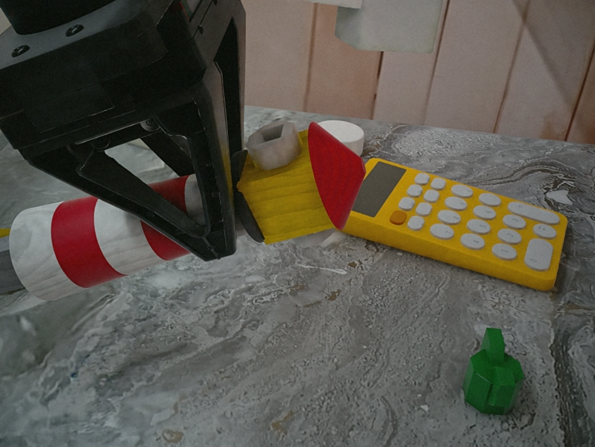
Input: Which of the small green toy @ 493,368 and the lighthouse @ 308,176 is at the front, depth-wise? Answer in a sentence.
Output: That's the lighthouse.
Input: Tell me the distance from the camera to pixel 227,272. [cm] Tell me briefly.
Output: Roughly 40.5 cm.
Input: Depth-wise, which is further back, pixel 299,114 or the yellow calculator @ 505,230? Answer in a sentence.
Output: That would be pixel 299,114.
